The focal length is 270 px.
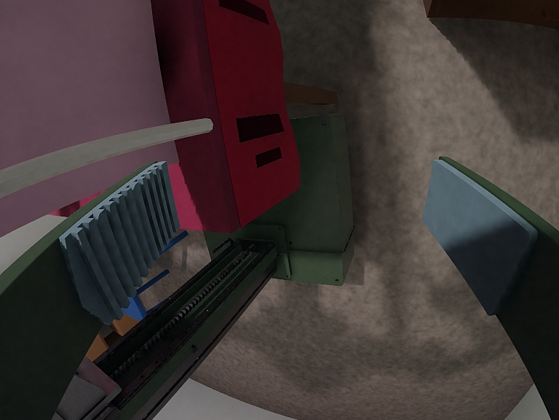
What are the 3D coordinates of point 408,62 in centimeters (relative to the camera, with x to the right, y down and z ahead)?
(40.8, -46.6, 69.0)

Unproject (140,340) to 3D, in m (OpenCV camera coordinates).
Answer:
(-0.297, 0.278, 0.474)

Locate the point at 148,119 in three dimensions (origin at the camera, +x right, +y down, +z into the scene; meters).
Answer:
(-0.111, -0.077, 0.199)

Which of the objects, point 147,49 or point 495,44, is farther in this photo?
point 495,44

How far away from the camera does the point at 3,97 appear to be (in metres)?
0.09

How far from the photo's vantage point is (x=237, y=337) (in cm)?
157.4

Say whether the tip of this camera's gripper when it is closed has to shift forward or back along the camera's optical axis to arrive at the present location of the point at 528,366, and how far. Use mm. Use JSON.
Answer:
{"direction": "back", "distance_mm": 52}

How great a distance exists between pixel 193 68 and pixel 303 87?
1.319ft

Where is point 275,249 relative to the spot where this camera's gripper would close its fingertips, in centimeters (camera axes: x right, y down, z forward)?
(-1.8, 12.0, 70.2)

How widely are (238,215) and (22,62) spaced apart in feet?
0.72

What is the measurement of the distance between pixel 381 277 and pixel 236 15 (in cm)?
102.1

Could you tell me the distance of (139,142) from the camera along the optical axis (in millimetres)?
143

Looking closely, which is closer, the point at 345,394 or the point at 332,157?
the point at 332,157

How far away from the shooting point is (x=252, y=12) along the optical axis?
0.24 metres

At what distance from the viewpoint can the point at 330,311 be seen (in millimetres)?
1180

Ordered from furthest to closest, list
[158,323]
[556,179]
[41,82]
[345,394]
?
[345,394] > [556,179] > [158,323] > [41,82]

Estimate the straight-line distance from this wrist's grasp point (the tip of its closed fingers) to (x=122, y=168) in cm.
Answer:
16.1

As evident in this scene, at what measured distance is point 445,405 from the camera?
1108mm

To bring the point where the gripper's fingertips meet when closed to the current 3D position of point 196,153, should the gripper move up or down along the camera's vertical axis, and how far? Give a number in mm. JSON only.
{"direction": "up", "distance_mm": 44}

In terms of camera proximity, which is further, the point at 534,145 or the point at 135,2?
the point at 534,145

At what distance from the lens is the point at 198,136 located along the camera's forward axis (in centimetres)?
21.5

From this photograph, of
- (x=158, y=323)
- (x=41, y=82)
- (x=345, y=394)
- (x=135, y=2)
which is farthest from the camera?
(x=345, y=394)

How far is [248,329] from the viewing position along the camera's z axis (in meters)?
1.49

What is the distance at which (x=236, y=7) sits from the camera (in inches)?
8.69

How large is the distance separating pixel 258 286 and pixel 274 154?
0.53 m

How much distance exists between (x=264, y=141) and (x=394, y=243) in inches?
32.01

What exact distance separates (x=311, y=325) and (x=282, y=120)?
118.0 cm
